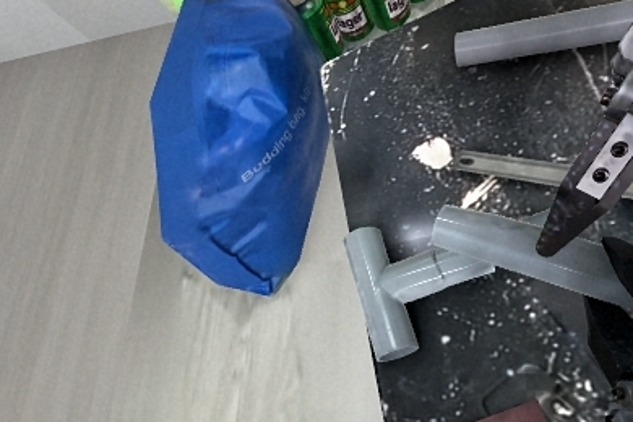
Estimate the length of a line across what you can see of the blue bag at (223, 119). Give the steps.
Real span ≈ 24.7 cm
Opposite edges: (149, 103), (327, 142)
Span in pixels = √((327 − 149)² + (142 − 103)²) = 182 px
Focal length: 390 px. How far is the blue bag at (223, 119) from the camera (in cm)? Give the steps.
Distance from the camera = focal length × real span ÷ span in pixels = 390 × 24.7 ÷ 182 = 52.9 cm
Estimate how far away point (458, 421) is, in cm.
28.3
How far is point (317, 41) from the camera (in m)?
0.642
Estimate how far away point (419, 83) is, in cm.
37.8
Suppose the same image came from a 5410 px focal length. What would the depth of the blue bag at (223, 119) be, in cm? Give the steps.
Distance from the camera = focal length × real span ÷ span in pixels = 5410 × 24.7 ÷ 182 = 734.2 cm
